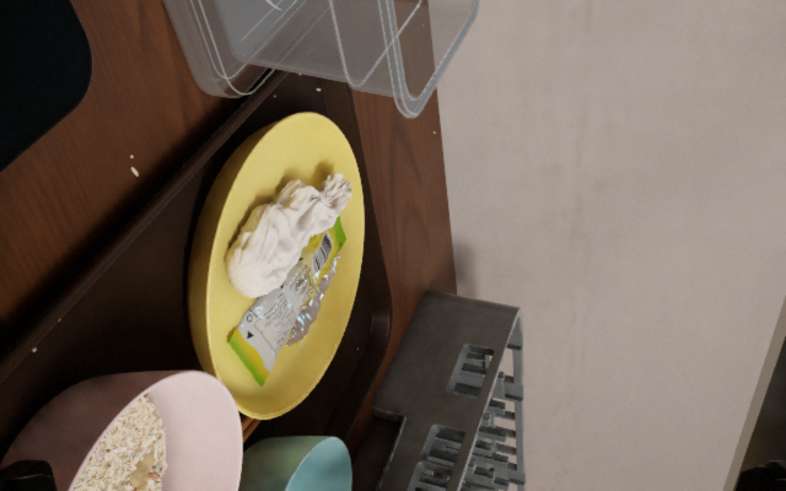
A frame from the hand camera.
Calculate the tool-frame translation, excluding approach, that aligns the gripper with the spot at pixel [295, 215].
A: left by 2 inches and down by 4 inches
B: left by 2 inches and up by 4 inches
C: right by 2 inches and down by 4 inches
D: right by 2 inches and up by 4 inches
A
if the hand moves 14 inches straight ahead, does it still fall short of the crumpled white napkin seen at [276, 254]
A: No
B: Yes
A
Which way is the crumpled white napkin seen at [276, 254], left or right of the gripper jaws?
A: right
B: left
B
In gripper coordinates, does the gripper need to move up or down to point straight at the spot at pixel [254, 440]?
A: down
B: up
A
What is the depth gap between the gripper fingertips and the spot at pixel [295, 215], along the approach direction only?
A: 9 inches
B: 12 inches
B
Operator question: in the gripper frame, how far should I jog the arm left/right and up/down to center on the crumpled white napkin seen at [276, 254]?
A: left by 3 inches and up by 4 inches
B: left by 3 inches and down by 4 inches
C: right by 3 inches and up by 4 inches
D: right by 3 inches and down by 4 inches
B
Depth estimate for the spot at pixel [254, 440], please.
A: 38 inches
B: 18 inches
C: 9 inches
B
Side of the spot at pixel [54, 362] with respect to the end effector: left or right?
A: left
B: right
A
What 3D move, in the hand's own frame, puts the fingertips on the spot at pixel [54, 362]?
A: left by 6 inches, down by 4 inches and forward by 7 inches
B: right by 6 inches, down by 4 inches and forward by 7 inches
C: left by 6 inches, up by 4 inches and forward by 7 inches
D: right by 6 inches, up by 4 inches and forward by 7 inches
A
